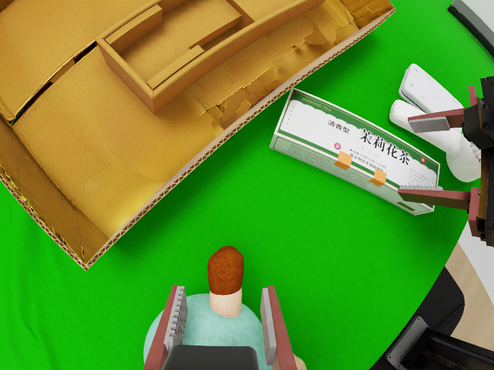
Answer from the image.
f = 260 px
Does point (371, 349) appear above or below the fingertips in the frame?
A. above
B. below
B.
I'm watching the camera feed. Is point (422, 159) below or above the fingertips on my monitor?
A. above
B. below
A.
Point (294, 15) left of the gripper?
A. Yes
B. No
B.
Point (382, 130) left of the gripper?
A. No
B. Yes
A.
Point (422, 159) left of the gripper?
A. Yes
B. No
B.
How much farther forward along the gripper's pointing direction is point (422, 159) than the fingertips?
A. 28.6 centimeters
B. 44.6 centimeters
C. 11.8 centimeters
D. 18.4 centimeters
C.
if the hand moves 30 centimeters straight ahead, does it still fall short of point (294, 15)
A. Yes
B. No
B.
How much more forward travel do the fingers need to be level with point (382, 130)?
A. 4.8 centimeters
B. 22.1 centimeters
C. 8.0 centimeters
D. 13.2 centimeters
D.
